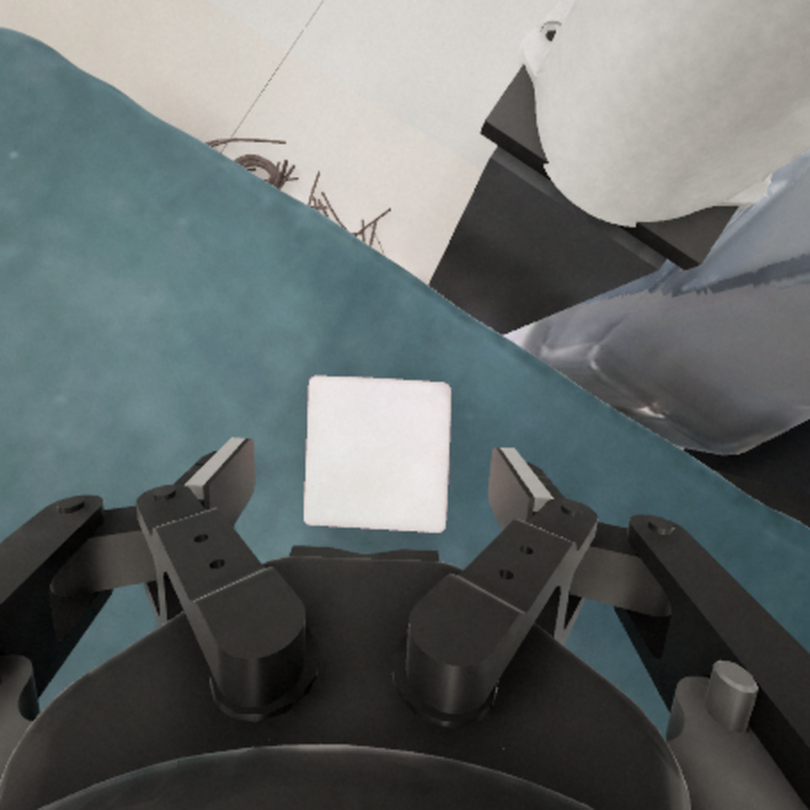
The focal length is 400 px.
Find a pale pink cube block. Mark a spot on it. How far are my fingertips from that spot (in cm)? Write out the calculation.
Where the fingertips would meet: pixel (372, 461), depth ≈ 15.2 cm
Pale pink cube block: pixel (382, 446), depth ≈ 19.8 cm
Ahead = object depth - fingertip depth = 19.8 - 15.2 = 4.6 cm
Right of the fingertips ≈ 0.3 cm
Down from the fingertips ≈ 0.3 cm
Straight-line distance = √(ahead² + right² + down²) = √(4.6² + 0.3² + 0.3²) = 4.6 cm
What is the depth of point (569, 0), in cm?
26.6
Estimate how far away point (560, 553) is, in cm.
7.6
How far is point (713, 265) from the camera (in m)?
0.40
